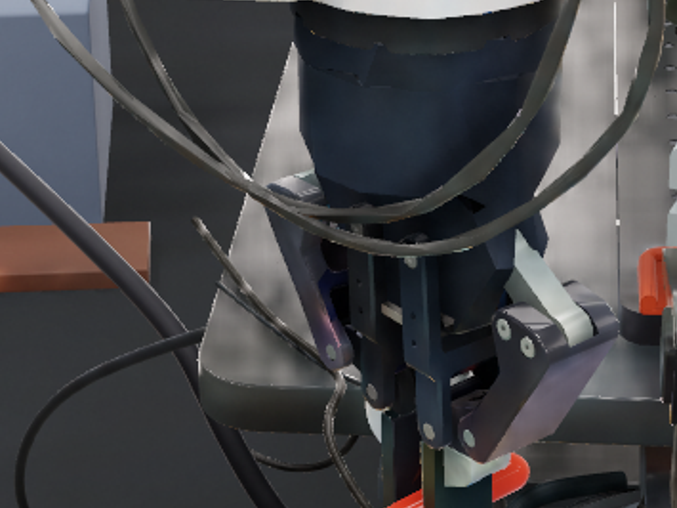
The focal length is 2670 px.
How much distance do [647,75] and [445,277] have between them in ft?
0.348

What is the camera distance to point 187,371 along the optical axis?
126.4 cm

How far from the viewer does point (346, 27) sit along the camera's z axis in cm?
69.7

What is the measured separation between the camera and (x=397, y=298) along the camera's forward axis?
0.763 meters

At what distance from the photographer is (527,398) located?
28.46 inches

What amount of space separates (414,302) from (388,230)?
0.025 meters

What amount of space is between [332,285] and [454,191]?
0.345 feet

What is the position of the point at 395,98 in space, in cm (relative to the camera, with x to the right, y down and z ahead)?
(1.5, -4.1, 70.2)

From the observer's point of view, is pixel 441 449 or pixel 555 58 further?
pixel 441 449

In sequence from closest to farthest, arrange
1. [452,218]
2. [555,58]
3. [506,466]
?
1. [555,58]
2. [452,218]
3. [506,466]

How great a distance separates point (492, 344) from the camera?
30.02 inches

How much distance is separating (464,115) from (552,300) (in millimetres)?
57

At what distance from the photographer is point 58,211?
134.3cm

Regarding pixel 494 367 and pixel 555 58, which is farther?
pixel 494 367

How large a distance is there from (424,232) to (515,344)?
45 mm

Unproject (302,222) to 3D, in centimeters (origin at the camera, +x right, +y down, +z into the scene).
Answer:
(-1.0, -0.9, 73.3)

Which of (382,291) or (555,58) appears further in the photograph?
(382,291)

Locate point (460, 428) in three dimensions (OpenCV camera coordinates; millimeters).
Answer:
(34, 49, 752)

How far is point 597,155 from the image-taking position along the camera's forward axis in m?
0.677

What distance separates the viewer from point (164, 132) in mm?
750

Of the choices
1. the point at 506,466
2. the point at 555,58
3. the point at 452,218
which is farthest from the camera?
the point at 506,466

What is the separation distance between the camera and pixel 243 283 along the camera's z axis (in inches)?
38.88

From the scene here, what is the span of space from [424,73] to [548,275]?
0.227ft
